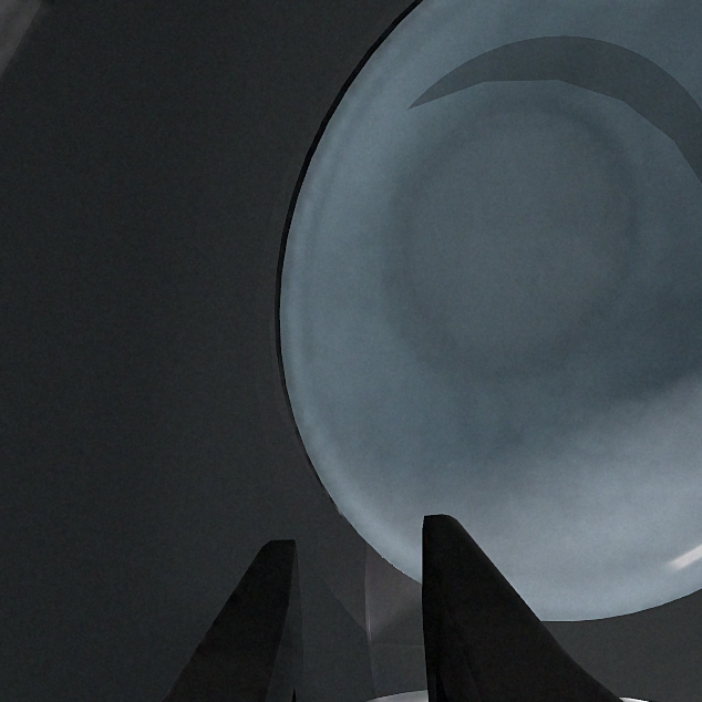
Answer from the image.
distance from camera to the surface at x=658, y=350:
211 mm.
distance from fingertips to the surface at x=647, y=439:
105 mm.
lateral move to align with the surface at x=658, y=350:
Right: 60 mm.
